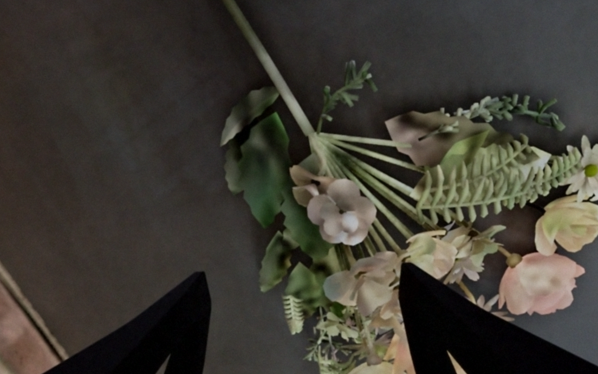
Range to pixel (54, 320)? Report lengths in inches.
It's 17.0 in away.

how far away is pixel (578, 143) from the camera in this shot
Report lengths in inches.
About 7.0 in from the camera.

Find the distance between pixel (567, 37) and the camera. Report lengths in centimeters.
I'd say 16.2 cm.

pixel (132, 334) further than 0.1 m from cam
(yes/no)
no

